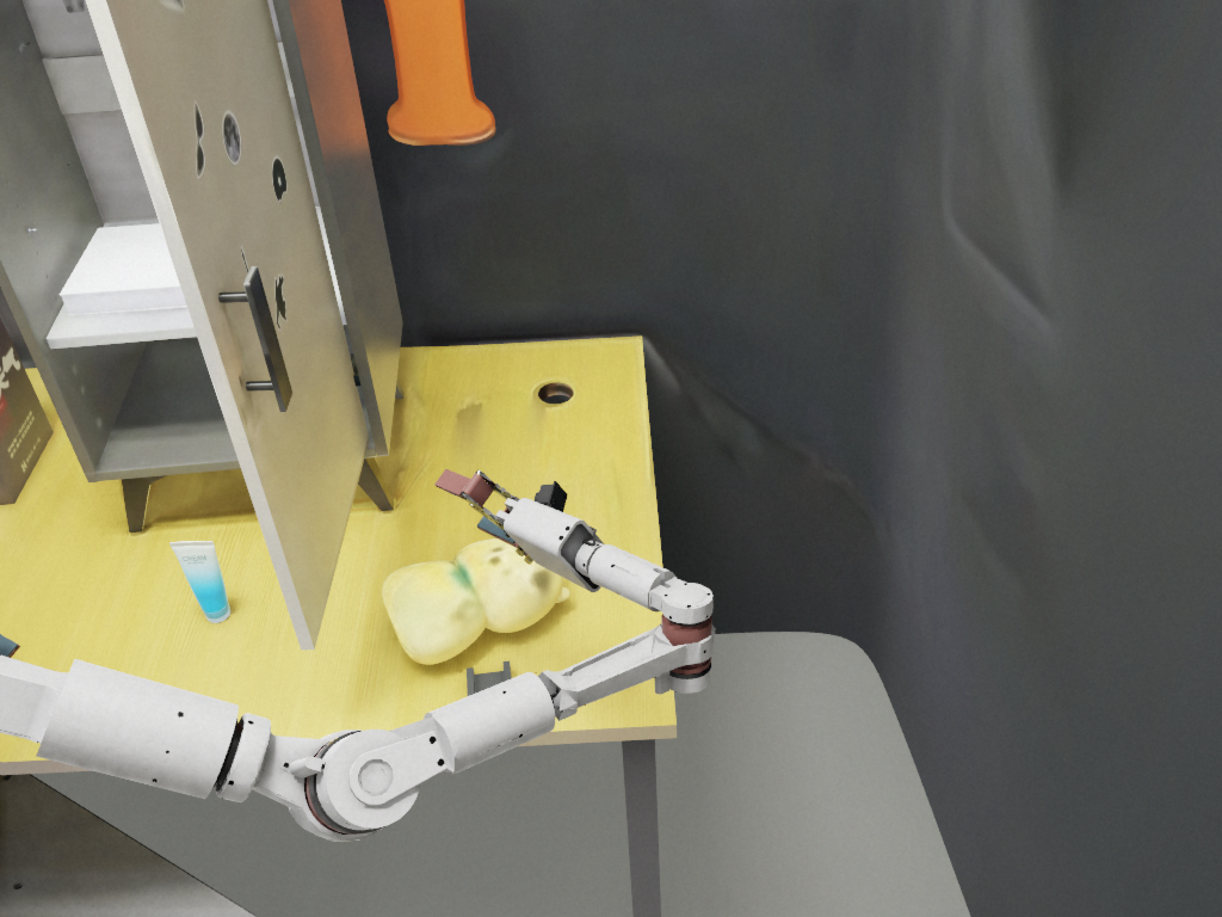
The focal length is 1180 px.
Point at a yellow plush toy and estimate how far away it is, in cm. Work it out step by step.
Location: (493, 583)
Opposite edges: (458, 552), (489, 629)
Size in the image = √((489 − 458)² + (629 − 552)²) = 83 px
Actual size ≈ 10.4 cm
Depth = focal length × actual size ÷ size in the image = 1180 × 10.4 ÷ 83 = 147.9 cm
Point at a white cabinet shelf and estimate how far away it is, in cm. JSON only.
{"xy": [81, 327], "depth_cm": 143.9}
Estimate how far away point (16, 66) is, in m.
1.41
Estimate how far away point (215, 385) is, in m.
1.05
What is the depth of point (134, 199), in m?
1.62
